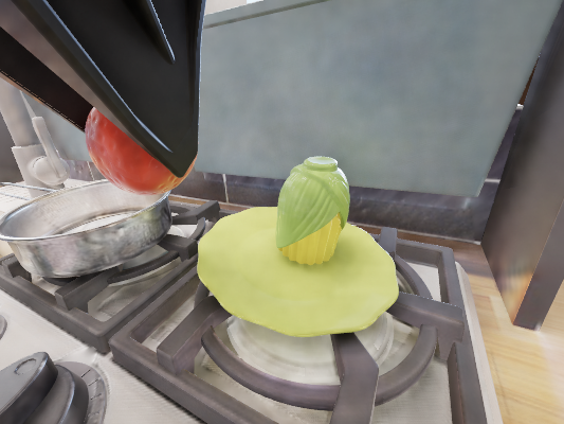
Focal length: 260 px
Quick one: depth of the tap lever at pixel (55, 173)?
0.300 metres.
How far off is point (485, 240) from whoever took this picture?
0.200 metres.
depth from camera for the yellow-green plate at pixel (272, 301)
0.108 metres.
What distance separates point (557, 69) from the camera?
0.139 metres.
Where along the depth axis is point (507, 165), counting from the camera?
0.182 metres.
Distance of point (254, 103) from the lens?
0.197 metres.
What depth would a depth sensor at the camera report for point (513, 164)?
0.172 metres.
